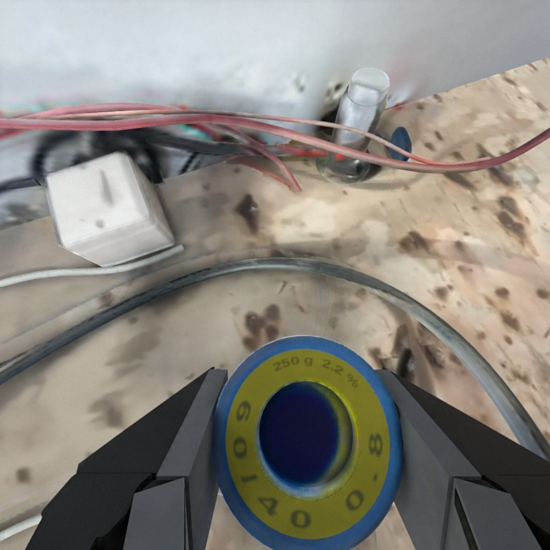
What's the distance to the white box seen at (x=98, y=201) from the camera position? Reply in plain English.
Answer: Roughly 151 mm.
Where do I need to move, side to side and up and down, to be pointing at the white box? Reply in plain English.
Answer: Shift 120 mm to the left and 80 mm up.
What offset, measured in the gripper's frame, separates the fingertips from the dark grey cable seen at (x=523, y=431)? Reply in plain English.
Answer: I'd say 94 mm to the right, 21 mm down and 10 mm forward.
